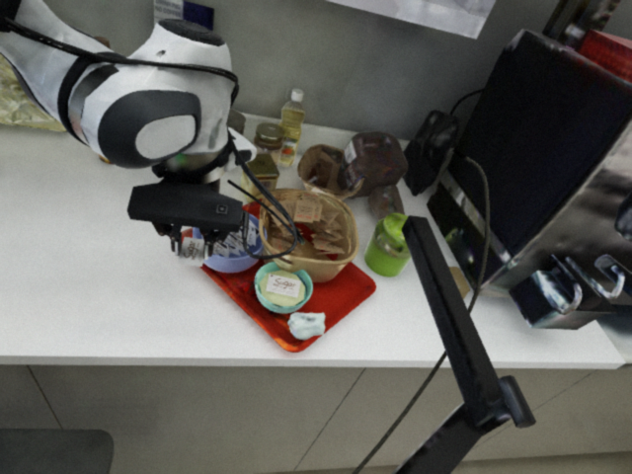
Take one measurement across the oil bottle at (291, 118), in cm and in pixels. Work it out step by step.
Physical size ≈ 21.2 cm
Opposite edges: (283, 166), (297, 89)
Size in the image = √((297 - 283)² + (166 - 89)²) = 78 px
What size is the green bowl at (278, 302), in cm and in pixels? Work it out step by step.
Physical size ≈ 10.6 cm
Opposite edges: (254, 281), (309, 296)
Size in the image = √((309 - 254)² + (296 - 281)²) = 57 px
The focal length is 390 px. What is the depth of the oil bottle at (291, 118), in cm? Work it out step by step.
Depth = focal length · physical size / size in the image = 390 · 21.2 / 78 = 106.0 cm
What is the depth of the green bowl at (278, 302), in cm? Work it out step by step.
Depth = focal length · physical size / size in the image = 390 · 10.6 / 57 = 72.5 cm
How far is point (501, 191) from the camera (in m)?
0.839
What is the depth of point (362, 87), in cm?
104.9
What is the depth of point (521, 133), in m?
0.796
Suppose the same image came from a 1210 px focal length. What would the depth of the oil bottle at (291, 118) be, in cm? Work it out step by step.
Depth = focal length · physical size / size in the image = 1210 · 21.2 / 78 = 328.9 cm
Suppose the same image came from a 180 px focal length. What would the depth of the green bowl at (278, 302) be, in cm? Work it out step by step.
Depth = focal length · physical size / size in the image = 180 · 10.6 / 57 = 33.5 cm
